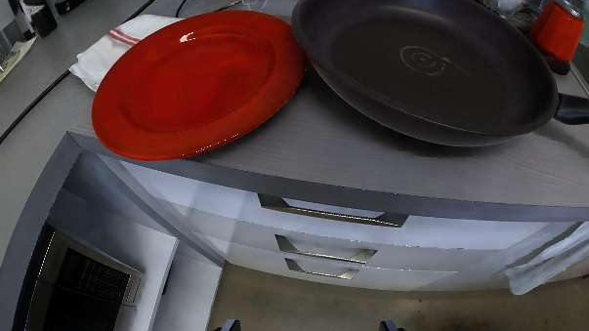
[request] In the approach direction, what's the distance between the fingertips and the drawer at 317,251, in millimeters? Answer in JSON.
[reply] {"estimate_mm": 357}
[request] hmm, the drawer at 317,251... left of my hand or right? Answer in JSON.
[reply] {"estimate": "right"}
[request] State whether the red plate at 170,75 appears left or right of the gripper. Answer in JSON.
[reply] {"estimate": "left"}
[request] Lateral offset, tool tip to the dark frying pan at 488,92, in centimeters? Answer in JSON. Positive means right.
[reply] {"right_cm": 21.1}
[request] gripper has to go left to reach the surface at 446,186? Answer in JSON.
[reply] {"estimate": false}
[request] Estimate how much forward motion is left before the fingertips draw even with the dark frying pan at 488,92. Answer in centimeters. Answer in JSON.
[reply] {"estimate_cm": 9.8}
